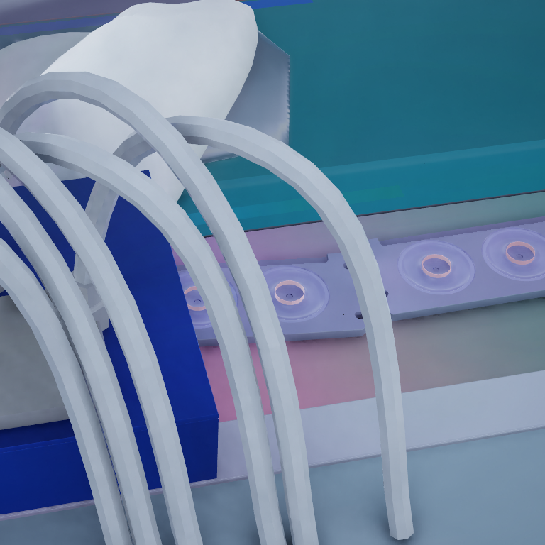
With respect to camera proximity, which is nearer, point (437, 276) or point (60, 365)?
point (60, 365)

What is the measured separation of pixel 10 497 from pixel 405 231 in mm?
358

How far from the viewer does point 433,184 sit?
3.652ft

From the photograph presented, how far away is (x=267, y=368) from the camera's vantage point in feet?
2.514

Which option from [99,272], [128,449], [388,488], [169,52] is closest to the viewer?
[99,272]

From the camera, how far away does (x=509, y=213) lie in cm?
109.5

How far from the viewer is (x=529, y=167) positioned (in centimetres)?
113.3

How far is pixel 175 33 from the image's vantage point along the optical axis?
1.144m

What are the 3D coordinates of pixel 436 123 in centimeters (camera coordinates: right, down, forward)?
(12.8, -11.6, 116.9)

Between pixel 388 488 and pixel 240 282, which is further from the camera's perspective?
pixel 388 488

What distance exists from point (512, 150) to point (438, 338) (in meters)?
0.211

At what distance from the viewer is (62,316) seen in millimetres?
721

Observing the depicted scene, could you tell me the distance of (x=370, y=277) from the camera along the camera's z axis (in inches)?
29.44

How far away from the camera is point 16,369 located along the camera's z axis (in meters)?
0.867

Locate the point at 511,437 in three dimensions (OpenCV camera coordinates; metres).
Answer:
(0.150, 0.104, 0.945)
